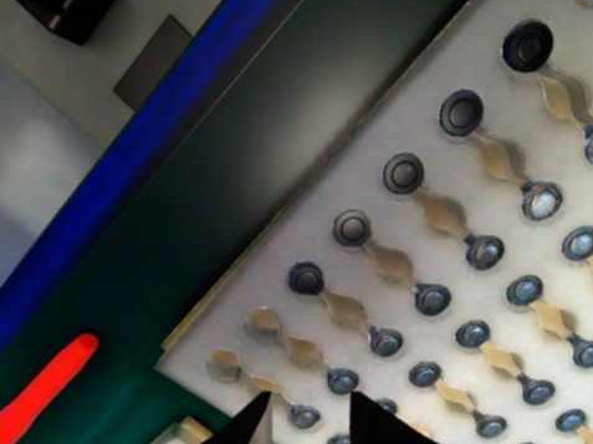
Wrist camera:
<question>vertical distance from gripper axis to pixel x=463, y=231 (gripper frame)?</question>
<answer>Moving 51 millimeters up aligns it.</answer>
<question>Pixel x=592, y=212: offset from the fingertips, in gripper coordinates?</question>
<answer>In the end effector's own frame, reaching pixel x=592, y=212 takes a move of 88 millimeters to the right, 58 millimeters up and 12 millimeters forward.</answer>
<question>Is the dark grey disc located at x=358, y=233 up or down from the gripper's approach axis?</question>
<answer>To aim directly at the dark grey disc located at x=358, y=233, the end effector must shift, in its own frame, up.</answer>
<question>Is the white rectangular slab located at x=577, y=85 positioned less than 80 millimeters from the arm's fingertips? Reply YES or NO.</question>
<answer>NO</answer>
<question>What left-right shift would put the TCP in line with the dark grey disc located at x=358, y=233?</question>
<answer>Looks like 15 millimeters to the right.</answer>
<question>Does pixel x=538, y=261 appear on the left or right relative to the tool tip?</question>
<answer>Right, that's it.</answer>
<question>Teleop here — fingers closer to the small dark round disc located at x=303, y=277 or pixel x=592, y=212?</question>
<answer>The small dark round disc located at x=303, y=277 is the closer one.</answer>
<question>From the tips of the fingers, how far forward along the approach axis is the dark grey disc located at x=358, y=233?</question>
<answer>About 13 millimeters along the axis.</answer>
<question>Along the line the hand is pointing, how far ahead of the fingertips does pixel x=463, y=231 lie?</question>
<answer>About 19 millimeters, forward only.</answer>
